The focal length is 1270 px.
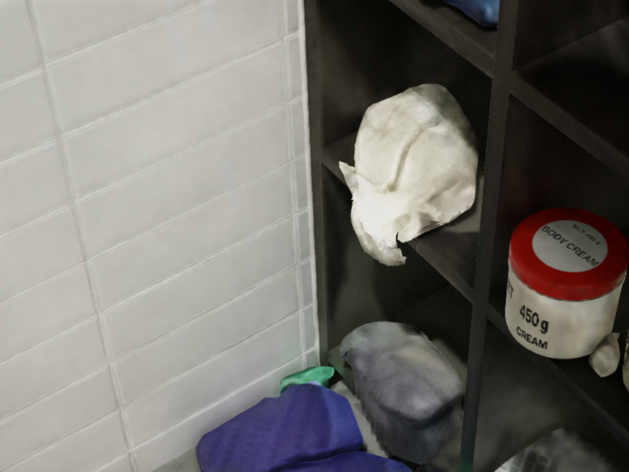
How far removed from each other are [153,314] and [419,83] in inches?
13.93

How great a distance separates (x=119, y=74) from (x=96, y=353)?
1.050ft

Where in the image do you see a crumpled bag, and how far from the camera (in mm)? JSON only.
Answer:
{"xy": [410, 147], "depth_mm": 1166}

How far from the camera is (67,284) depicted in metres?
1.18

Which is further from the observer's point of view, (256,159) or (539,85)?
(256,159)

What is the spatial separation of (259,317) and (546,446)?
0.33m

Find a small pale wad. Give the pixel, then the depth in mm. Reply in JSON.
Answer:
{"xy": [605, 360], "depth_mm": 1022}

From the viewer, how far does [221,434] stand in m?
1.44

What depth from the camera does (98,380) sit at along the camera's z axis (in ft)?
4.21

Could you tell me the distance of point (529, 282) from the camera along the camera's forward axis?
99.7cm

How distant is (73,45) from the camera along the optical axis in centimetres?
102.5

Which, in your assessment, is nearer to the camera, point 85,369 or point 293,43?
point 293,43

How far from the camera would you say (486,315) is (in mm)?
1105

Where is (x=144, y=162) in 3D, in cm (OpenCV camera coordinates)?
(-15.3, -6.6, 114.8)

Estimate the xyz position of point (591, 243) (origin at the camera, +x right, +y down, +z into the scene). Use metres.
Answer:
(0.220, 0.006, 1.013)

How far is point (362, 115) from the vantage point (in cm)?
125.2

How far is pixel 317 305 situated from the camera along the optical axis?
142.9cm

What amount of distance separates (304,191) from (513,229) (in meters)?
0.32

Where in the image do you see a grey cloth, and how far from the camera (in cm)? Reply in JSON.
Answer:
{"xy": [422, 408], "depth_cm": 128.2}

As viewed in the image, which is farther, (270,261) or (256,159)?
(270,261)
